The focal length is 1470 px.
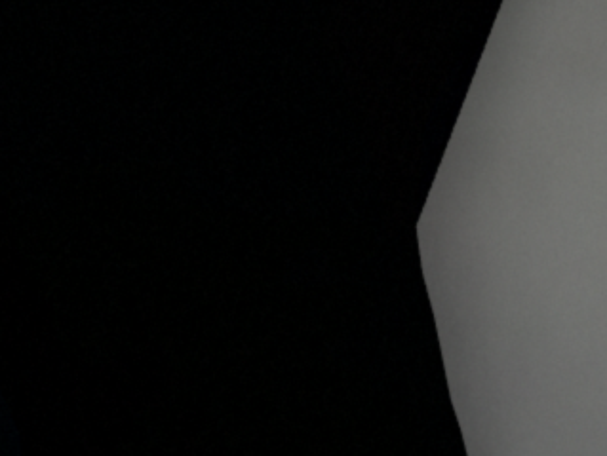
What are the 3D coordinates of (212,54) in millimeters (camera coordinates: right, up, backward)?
(-7, 13, -114)

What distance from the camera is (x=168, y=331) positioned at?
0.12 metres

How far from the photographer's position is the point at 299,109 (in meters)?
0.12

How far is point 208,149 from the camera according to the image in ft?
0.38

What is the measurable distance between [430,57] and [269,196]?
1.7cm

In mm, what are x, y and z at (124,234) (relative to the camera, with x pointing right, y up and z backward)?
(-14, -1, -120)

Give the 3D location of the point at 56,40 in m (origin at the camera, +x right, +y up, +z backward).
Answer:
(-0.019, 0.015, -0.116)

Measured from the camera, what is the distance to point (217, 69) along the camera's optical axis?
114 mm

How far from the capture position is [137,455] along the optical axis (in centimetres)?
12.5

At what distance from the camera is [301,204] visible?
117 mm

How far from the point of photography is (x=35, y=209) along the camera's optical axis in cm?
12.2

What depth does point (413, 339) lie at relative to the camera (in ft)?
0.40

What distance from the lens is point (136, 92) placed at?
11.7cm
